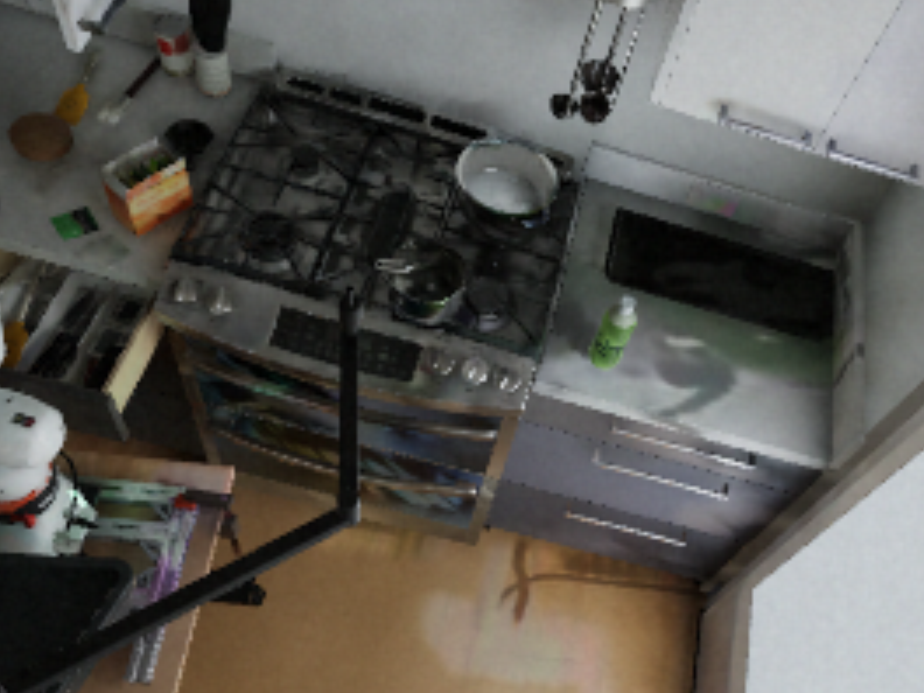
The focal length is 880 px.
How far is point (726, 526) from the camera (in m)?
2.280
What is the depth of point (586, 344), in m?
1.906
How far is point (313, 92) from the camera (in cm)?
202.2
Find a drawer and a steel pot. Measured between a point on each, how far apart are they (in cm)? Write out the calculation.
Drawer: pixel (617, 488), depth ≈ 220.5 cm
Steel pot: pixel (502, 187), depth ≈ 201.3 cm
Difference across the image ≈ 76.0 cm
Depth difference = 220.5 − 201.3 = 19.2 cm
Total distance = √(difference across the image² + depth difference²) = √(76.0² + 19.2²) = 78.4 cm
